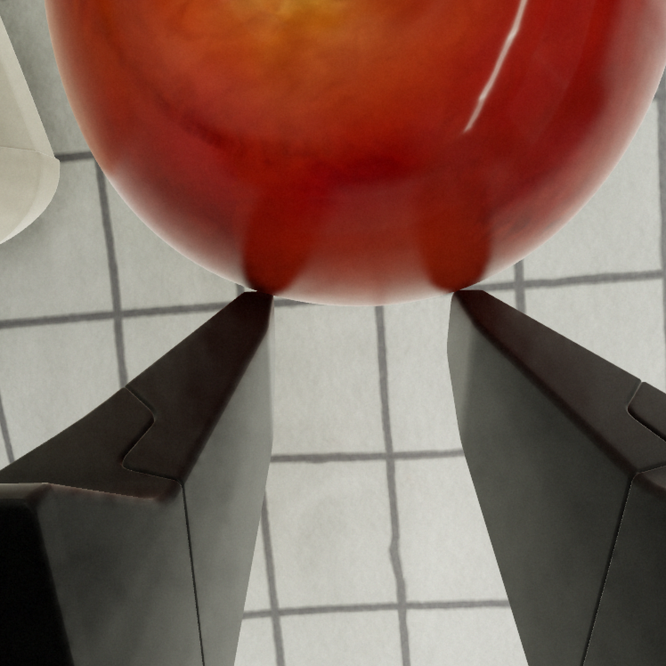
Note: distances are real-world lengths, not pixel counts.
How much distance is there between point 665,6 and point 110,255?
17.9 cm

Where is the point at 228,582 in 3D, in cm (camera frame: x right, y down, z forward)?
(-1.0, 2.5, 7.8)

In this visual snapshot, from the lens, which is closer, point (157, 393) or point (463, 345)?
point (157, 393)

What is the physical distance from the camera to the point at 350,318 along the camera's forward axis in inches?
8.81

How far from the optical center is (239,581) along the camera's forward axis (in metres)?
0.083

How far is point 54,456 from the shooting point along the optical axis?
0.202 ft

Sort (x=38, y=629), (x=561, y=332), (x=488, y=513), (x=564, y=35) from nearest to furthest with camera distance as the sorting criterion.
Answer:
(x=38, y=629) < (x=564, y=35) < (x=488, y=513) < (x=561, y=332)

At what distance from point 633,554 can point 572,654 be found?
0.059ft

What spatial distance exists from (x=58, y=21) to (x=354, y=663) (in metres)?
0.208

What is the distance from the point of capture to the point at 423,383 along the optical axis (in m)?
0.222

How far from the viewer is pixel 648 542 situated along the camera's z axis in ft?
0.190

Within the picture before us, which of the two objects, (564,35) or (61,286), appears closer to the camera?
(564,35)

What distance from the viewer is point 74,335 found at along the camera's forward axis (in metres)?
0.232

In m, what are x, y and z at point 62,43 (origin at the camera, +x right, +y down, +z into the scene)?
(-0.030, -0.033, 0.087)

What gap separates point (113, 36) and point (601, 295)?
16.7 cm

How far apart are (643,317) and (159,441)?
0.180 m

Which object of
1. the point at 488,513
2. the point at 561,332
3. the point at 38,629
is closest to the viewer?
the point at 38,629

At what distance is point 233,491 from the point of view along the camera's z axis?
0.078 meters

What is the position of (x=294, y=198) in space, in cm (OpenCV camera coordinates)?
(-0.4, -1.4, 7.9)

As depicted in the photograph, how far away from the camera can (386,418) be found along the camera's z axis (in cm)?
22.5

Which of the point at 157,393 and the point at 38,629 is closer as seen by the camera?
the point at 38,629

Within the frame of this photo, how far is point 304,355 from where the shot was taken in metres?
0.226

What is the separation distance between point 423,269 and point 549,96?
0.91 inches
